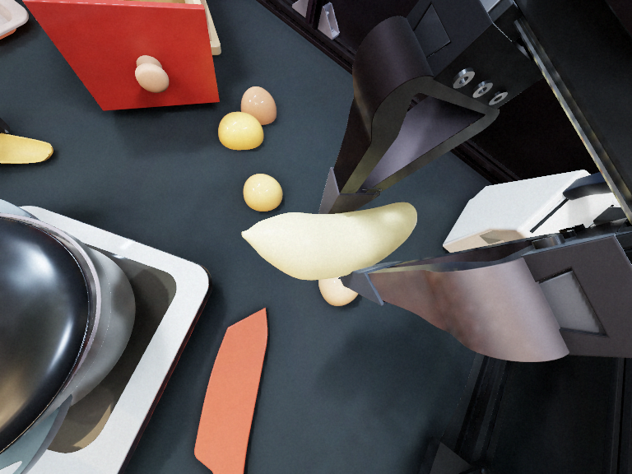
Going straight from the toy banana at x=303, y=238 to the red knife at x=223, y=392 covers 7 inches.
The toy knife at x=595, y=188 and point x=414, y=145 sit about 6 inches from each other.
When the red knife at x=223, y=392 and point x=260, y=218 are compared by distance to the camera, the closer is the red knife at x=223, y=392.
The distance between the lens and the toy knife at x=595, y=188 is 6 inches.
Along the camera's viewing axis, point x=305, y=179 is 11 inches out.
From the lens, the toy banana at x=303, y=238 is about 3 inches away.
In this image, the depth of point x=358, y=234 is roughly 4 inches.
